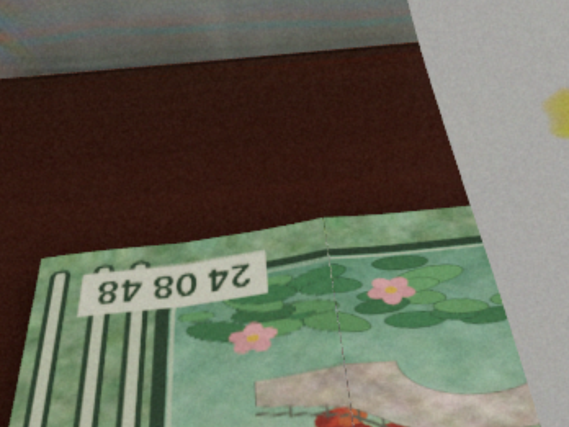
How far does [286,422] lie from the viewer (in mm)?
273

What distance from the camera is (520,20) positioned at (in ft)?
1.232

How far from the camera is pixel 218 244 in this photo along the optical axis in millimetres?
338

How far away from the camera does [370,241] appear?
1.079 feet

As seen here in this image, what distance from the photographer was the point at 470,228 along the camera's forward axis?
1.084 ft

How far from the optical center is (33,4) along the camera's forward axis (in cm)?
45.1

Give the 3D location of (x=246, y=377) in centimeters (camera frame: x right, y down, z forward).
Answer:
(-0.9, 3.9, 28.9)

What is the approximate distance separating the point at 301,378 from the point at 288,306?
29 mm

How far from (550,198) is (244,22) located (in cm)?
20.4

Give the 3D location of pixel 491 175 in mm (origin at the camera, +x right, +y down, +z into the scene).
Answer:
(52, -9, 304)

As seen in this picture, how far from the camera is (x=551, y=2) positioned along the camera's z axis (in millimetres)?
381

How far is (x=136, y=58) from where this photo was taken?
47.1 centimetres

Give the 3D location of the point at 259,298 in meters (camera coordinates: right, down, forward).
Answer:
(-0.007, 0.022, 0.314)

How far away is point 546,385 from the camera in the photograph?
0.776ft
